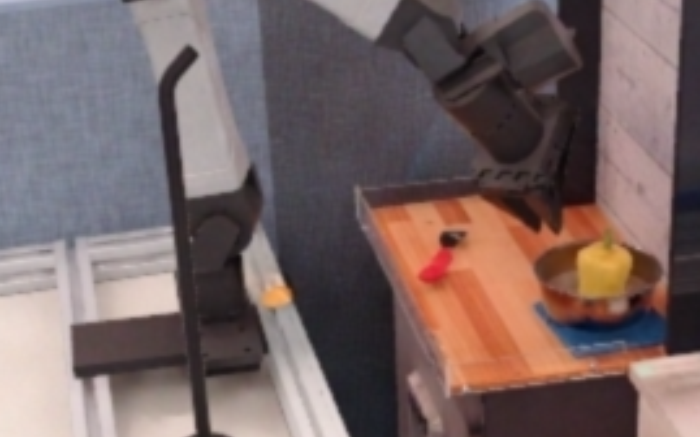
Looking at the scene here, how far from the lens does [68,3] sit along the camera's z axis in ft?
5.456

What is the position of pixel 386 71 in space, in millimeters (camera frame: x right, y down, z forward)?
(40, -167, 1769)

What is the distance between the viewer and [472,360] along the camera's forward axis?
1444 mm

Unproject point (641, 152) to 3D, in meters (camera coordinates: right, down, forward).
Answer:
(0.291, -0.066, 1.581)

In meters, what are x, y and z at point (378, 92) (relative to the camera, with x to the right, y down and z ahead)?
(0.032, -0.144, 1.778)

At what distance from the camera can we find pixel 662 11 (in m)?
1.481

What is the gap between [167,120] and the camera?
1.240 meters

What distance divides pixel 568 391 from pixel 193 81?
447 mm

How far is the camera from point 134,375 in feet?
5.030

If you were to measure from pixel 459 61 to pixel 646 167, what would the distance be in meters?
0.320

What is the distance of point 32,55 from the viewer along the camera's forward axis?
5.516 ft

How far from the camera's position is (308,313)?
1.878m

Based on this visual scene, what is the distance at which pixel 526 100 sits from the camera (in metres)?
1.468

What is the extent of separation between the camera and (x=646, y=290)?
56.67 inches

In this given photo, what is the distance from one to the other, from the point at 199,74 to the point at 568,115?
34.7 cm
